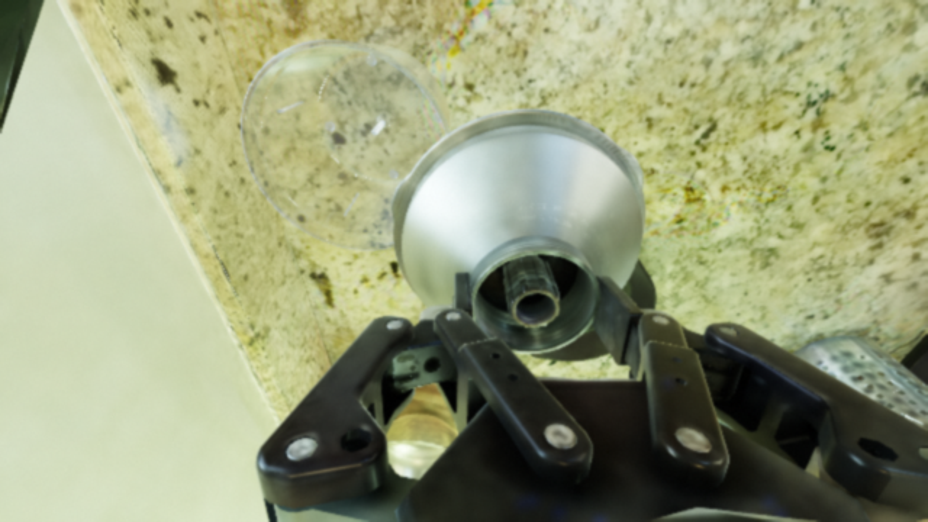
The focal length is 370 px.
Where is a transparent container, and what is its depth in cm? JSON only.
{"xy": [321, 164], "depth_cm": 31.9}
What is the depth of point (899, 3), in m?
0.271
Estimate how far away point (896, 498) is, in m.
0.071
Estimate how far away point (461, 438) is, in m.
0.078
